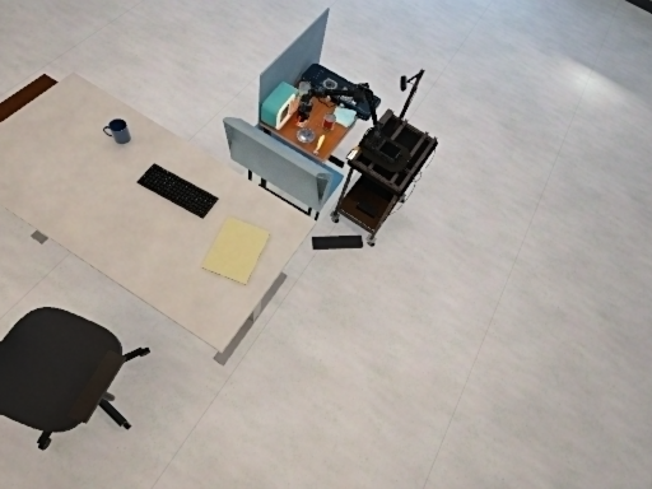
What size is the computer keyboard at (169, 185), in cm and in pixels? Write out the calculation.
Actual size ≈ 35.6 cm
Endpoints: (145, 172), (211, 208)
Apparent size = √((211 − 145)² + (208 − 172)²) = 75 px
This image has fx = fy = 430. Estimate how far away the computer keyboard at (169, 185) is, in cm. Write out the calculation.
Depth = focal length × actual size ÷ apparent size = 430 × 35.6 ÷ 75 = 204.1 cm
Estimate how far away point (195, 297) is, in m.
1.81
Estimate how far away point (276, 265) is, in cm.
193.3
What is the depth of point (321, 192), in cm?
224.9
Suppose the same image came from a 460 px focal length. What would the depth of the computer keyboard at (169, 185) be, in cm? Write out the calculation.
Depth = focal length × actual size ÷ apparent size = 460 × 35.6 ÷ 75 = 218.3 cm
